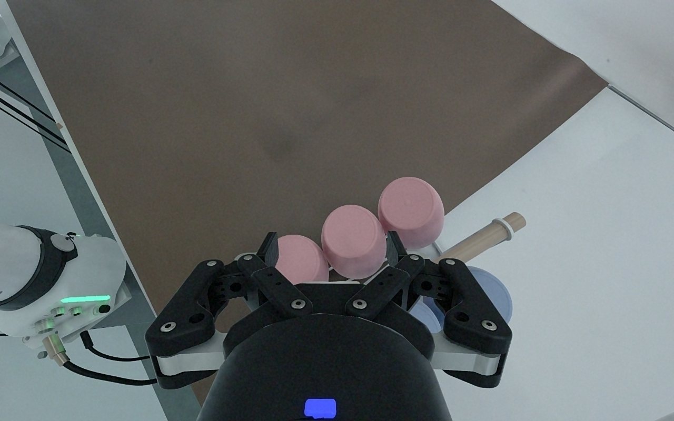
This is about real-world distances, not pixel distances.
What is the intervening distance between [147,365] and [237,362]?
1.372m

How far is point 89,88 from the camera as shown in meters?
0.553

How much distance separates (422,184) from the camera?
10.49 inches

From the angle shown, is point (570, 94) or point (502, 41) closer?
point (570, 94)

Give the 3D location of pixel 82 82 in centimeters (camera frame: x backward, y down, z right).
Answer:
(-55.9, -25.7, -51.2)

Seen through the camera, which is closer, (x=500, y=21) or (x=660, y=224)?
(x=660, y=224)

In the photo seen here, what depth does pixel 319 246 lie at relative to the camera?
42.0 cm

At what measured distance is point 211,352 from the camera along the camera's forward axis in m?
0.108

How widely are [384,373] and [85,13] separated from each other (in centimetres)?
93.2

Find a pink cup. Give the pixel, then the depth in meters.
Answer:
[366, 245], 0.259 meters

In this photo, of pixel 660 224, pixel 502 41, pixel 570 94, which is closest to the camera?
pixel 660 224

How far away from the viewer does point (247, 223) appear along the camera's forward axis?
0.441 meters

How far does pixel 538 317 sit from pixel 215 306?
16.10 inches

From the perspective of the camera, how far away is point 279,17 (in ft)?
1.869

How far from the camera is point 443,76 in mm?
494

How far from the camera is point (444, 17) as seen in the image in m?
0.534

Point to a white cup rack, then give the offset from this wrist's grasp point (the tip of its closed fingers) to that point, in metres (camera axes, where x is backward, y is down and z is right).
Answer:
(465, 250), offset (-0.010, 0.012, 0.107)

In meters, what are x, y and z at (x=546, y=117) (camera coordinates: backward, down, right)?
(-0.453, -0.152, 0.343)

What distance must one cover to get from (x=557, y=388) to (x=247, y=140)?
0.570 meters
